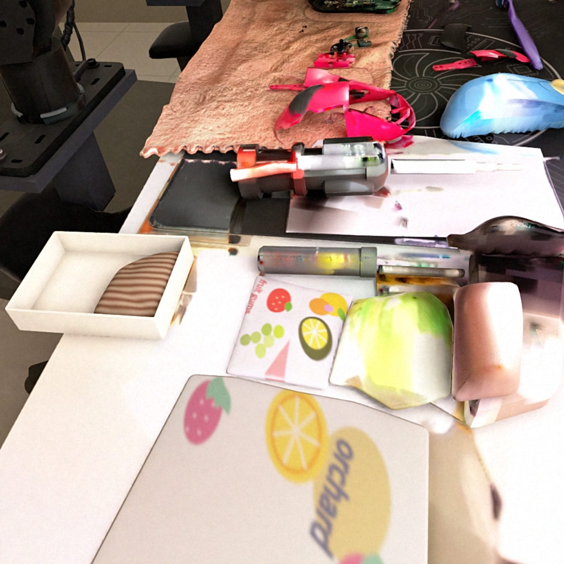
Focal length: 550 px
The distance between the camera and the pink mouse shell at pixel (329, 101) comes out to 45.7 cm.
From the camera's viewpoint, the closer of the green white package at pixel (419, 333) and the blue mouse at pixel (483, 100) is the green white package.
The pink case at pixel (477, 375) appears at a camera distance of 26.5 cm.
